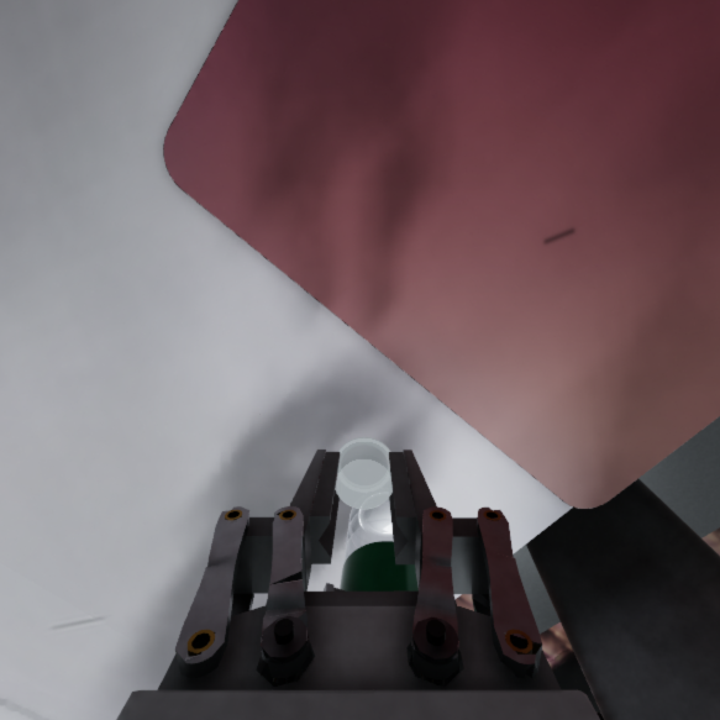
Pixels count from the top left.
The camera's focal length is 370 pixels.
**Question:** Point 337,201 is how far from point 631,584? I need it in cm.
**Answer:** 37.8 cm

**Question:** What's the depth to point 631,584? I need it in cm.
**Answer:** 30.2 cm

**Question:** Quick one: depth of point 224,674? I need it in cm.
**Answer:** 8.3 cm

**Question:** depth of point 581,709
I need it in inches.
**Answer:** 2.6 in

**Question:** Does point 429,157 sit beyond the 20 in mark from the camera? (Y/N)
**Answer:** N

